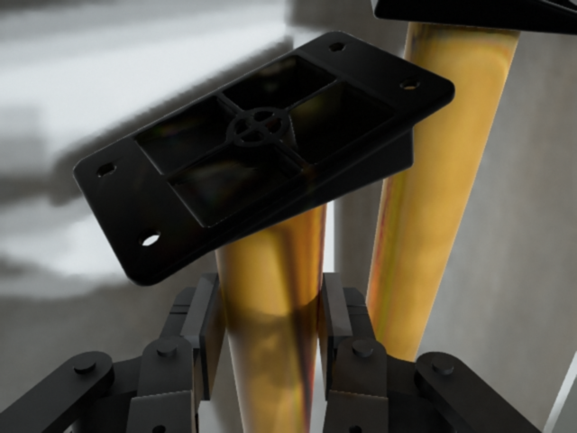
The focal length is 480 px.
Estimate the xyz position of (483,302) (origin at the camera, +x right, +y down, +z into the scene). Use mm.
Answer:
(100, 44, 248)

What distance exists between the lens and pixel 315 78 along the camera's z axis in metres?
0.135

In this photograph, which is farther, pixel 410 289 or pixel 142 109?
pixel 410 289

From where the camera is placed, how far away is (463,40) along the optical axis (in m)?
0.135

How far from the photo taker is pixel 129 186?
0.111 m

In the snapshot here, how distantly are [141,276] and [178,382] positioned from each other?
32 mm

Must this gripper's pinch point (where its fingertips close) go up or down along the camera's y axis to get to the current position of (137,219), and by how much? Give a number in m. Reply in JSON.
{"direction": "up", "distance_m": 0.029}

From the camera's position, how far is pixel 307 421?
195mm

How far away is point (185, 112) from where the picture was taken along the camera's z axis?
0.423ft

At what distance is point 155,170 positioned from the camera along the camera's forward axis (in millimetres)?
113

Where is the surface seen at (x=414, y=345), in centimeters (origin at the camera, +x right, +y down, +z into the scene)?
(5.8, 6.0, 22.5)

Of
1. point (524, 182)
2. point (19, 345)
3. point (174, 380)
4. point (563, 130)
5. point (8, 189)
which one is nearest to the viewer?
point (174, 380)

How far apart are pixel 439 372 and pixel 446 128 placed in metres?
0.077

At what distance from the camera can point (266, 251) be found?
0.123 metres

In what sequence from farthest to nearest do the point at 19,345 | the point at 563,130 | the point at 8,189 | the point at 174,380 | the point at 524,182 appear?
the point at 524,182
the point at 563,130
the point at 19,345
the point at 8,189
the point at 174,380

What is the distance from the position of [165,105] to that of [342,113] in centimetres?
5.7

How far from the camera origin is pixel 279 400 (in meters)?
0.170

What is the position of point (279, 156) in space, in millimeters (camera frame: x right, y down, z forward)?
(-2, -14, 112)

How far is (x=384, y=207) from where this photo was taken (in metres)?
0.186

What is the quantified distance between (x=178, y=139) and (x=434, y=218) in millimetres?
96

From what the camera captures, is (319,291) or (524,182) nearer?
(319,291)

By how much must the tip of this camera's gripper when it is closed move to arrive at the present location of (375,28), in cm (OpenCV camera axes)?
(3.9, -10.0, 2.3)

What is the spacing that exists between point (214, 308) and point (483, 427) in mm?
77

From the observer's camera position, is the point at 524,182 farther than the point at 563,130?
Yes

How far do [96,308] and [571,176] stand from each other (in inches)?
7.22

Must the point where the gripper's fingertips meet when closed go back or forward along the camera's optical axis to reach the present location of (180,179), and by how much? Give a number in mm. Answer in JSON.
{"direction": "back", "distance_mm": 47}

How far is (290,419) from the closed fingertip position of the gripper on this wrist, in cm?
5.1
